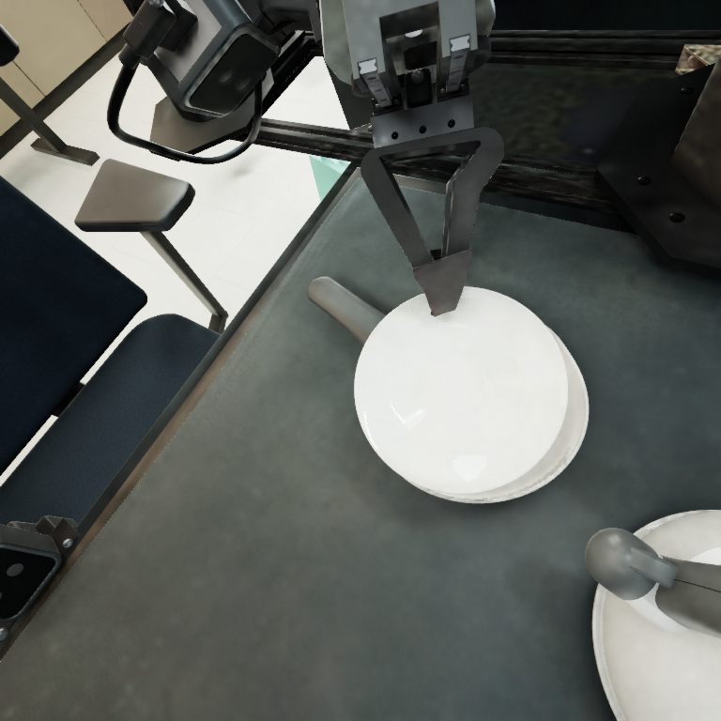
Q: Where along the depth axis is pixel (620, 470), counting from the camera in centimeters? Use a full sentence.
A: Pixel (620, 470) is at a depth of 21.8 centimeters.
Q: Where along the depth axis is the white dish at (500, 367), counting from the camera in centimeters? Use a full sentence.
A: The white dish at (500, 367) is at a depth of 19.6 centimeters.
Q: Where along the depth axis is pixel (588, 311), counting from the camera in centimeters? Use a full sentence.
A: Pixel (588, 311) is at a depth of 26.3 centimeters.
